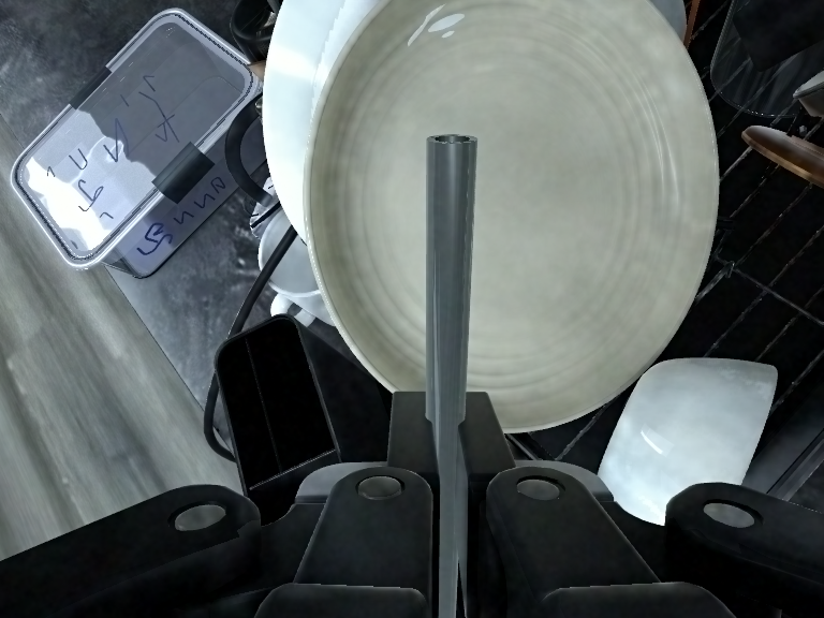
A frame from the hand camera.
- Sideways, where's the black curved band at <246, 118> compared to the fingertips in inches?
- 5.0 in left
- Question for the scene: gripper goes 15 in ahead in its facing direction — is the copper lid at <785, 148> still beyond it?
- no
- how far in front of the tool tip is the black curved band at <246, 118>, along the approach
Give it in inches.
- 12.3 in
- Is the copper lid at <785, 148> to your left, gripper-wise?
- no
- From the wrist camera's point of view, how high or low is the black curved band at <246, 118> relative to the gripper's aim in inches?
- 4.6 in up
